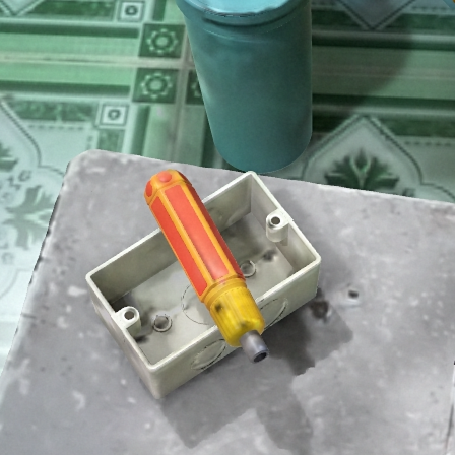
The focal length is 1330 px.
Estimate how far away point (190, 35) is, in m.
0.904
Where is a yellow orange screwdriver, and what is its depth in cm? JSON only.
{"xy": [202, 235], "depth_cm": 62.2}
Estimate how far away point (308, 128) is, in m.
1.018
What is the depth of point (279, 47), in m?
0.891
